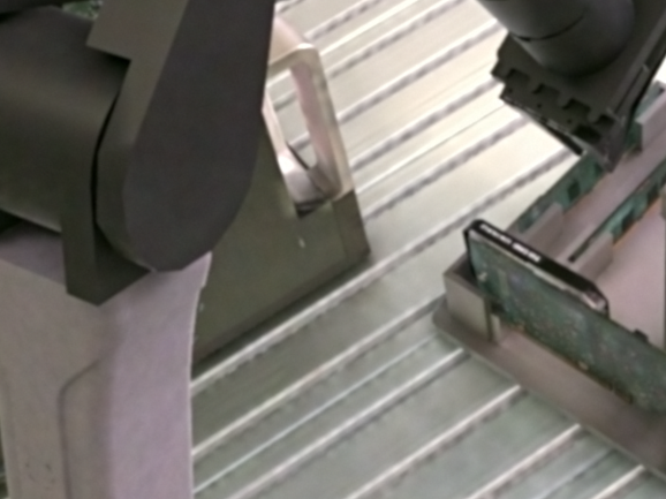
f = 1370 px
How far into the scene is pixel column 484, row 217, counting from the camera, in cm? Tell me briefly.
82.8 cm from the camera.

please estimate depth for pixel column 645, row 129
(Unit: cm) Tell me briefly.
That's 81.4 cm.

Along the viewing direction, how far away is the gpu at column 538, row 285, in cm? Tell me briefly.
I'd estimate 68.8 cm.

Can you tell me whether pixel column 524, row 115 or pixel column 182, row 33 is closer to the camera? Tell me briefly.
I'd say pixel column 182, row 33.

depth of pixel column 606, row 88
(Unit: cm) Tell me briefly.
It's about 70.6 cm away.

